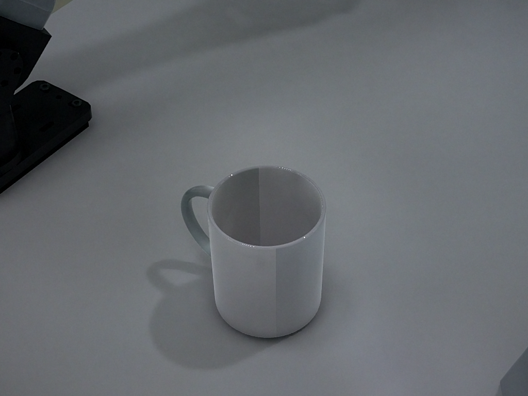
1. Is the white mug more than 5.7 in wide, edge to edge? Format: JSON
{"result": false}
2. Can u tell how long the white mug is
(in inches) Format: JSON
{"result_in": 4.8}
